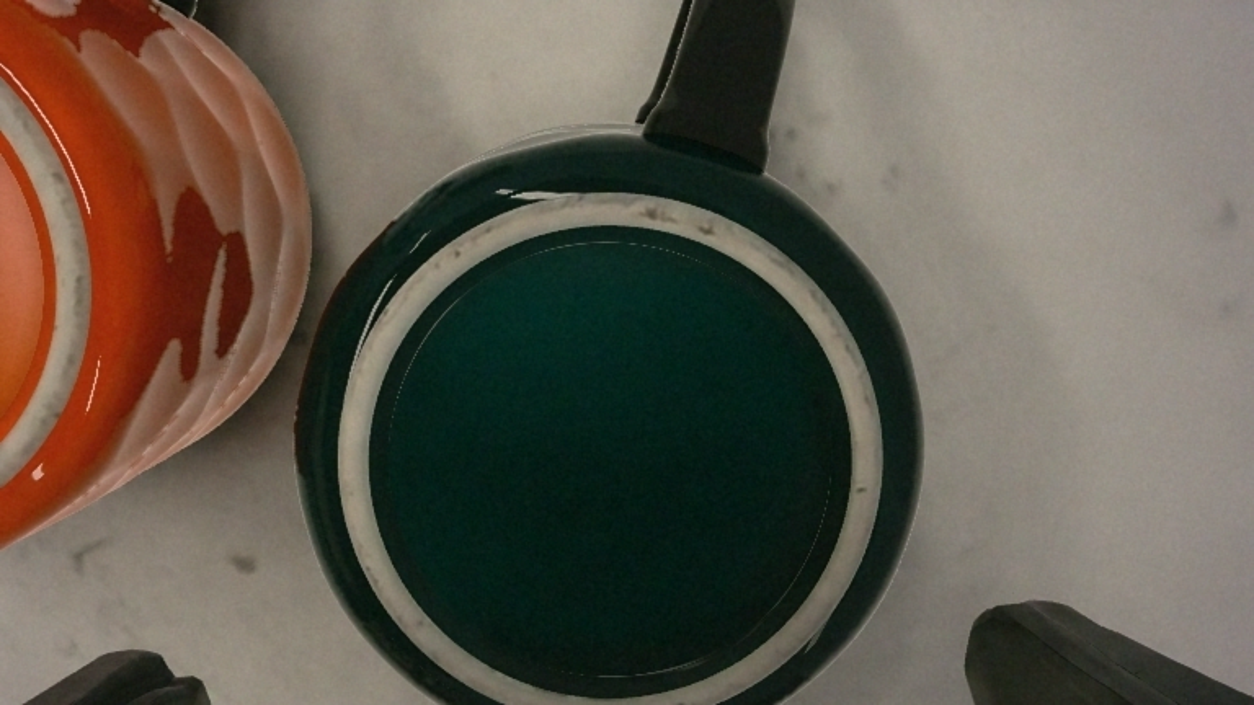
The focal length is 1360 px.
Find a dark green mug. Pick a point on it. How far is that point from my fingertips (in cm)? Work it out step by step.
Where the fingertips would meet: at (584, 612), depth ≈ 14.4 cm
Dark green mug: at (552, 315), depth ≈ 17.2 cm
Forward = object depth - fingertip depth = 17.2 - 14.4 = 2.8 cm
Right of the fingertips ≈ -0.5 cm
Down from the fingertips ≈ -3.2 cm
Total distance = √(forward² + right² + down²) = √(2.8² + (-0.5)² + (-3.2)²) = 4.3 cm
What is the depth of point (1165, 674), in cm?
11.8
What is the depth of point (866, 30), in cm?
25.0
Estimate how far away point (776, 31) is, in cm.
18.3
